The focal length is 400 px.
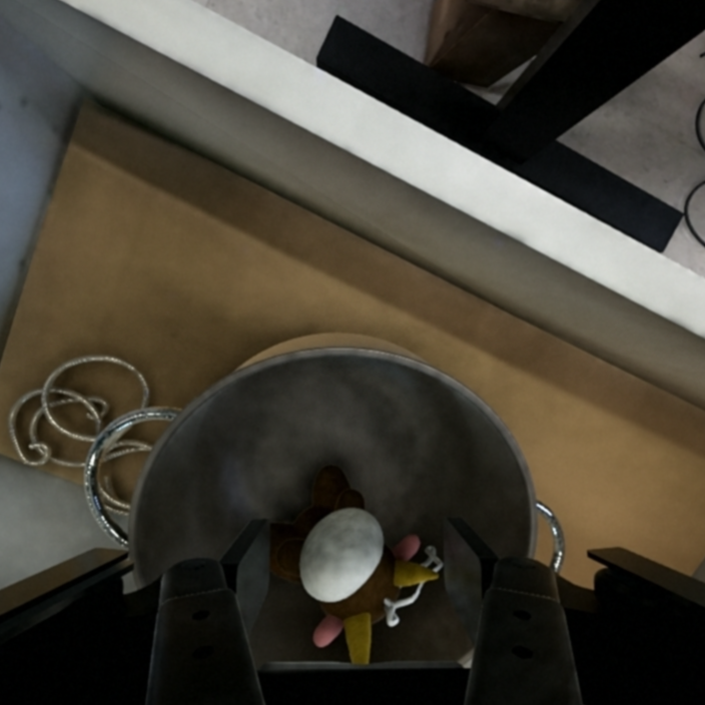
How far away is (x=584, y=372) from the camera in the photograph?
6.86 inches

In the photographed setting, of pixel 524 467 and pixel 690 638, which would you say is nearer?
pixel 690 638

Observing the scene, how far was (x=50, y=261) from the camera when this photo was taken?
0.15m

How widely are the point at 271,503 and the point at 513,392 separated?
0.12 m

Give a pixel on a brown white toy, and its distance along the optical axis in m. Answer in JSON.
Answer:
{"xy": [331, 544], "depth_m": 0.127}

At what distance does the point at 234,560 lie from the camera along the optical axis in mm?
95

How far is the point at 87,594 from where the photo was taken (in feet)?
0.24

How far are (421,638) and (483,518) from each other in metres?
0.05

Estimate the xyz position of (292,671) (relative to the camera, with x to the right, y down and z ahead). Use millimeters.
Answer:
(-8, 45, 56)

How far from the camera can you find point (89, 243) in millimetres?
151

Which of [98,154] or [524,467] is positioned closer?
[524,467]

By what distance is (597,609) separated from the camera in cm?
7.7

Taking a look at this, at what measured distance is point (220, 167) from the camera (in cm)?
14.8

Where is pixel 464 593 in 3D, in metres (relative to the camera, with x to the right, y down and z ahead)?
(0.029, 0.063, 0.105)

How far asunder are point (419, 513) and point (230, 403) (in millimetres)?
95

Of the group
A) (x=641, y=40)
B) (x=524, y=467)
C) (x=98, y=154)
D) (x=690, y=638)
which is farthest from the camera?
(x=641, y=40)

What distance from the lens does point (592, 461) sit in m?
0.18

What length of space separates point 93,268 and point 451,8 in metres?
0.64
